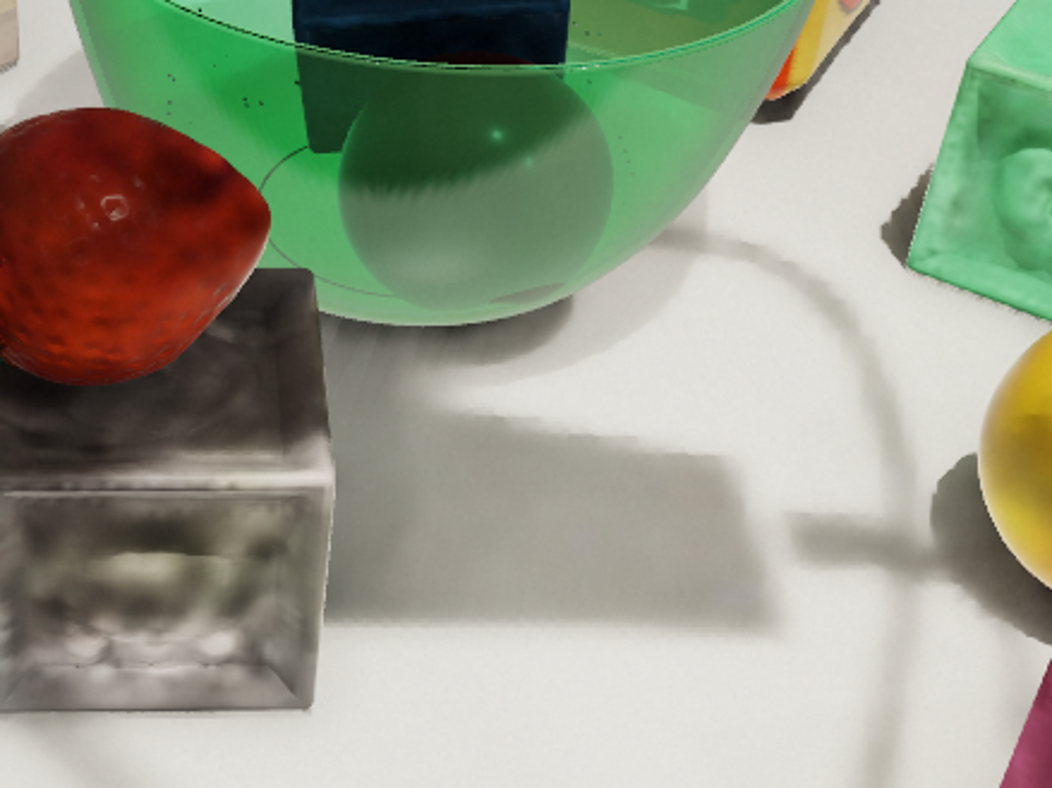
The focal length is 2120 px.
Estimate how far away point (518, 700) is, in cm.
35.8
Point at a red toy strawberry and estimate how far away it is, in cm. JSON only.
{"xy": [164, 245], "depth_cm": 31.2}
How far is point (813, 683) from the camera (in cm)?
36.3
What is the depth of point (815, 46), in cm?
48.4
